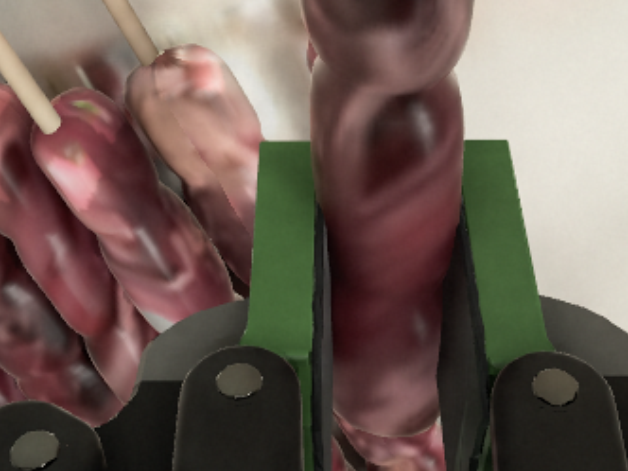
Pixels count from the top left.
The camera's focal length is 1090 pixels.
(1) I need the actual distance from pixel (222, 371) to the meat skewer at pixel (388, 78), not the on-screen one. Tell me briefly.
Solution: Estimated: 3.4 centimetres.
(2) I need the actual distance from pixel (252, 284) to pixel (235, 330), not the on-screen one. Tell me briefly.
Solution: Estimated: 0.5 centimetres.
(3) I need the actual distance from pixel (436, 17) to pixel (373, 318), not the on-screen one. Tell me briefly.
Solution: Estimated: 4.3 centimetres.
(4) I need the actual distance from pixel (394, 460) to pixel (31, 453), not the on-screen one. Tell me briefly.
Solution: Estimated: 17.7 centimetres.
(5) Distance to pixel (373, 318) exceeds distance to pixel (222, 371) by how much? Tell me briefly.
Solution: Approximately 2.7 centimetres.
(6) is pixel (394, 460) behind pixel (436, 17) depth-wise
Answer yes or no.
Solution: yes
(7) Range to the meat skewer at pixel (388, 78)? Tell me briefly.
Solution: Its depth is about 11.3 centimetres.
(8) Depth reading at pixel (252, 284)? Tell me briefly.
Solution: I'd estimate 12.2 centimetres.
